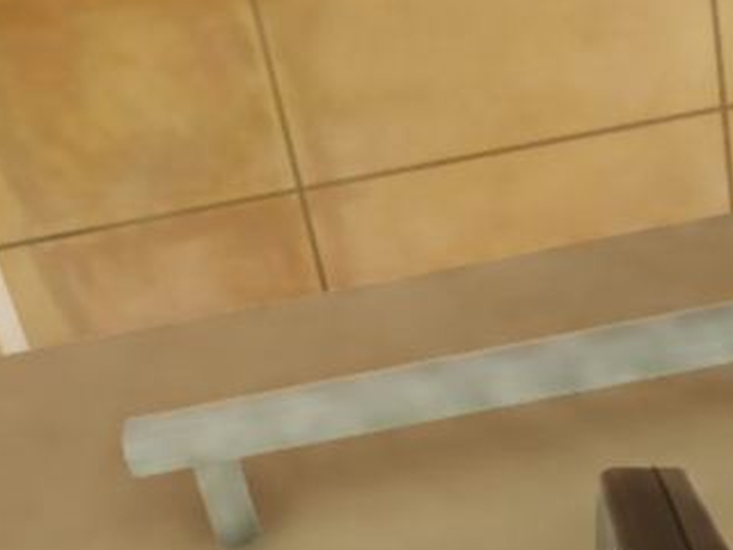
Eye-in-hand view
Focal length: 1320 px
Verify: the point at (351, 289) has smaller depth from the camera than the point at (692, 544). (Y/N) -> N
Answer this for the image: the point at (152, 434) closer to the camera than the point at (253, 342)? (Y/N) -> Y
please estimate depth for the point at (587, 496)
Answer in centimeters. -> 26.8
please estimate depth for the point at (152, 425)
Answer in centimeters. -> 26.8
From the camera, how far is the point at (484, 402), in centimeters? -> 26.2
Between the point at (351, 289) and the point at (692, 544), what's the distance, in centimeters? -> 23.6
